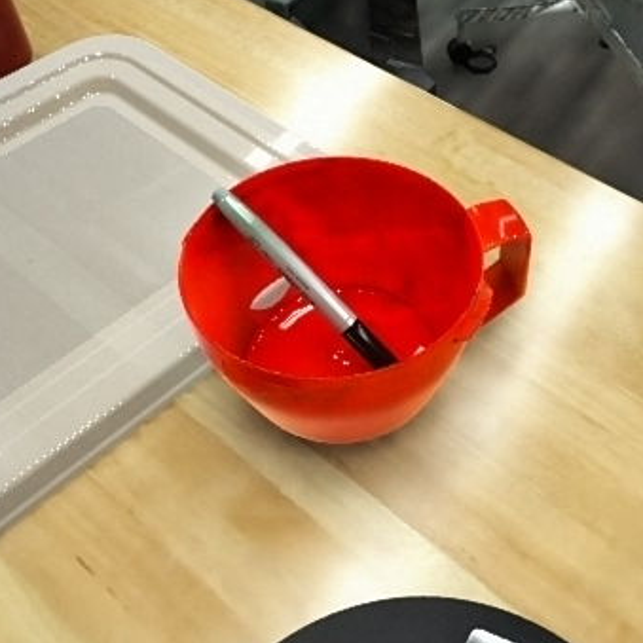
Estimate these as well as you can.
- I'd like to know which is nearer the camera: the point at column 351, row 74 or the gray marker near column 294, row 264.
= gray marker near column 294, row 264
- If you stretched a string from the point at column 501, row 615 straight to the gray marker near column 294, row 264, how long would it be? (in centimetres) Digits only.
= 29.4
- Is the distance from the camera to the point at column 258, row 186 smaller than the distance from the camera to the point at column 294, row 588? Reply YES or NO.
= NO
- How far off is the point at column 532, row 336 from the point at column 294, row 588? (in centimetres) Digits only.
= 18.1
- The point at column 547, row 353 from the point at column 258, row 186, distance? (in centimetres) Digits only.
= 17.1
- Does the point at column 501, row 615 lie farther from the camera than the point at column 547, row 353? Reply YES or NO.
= NO
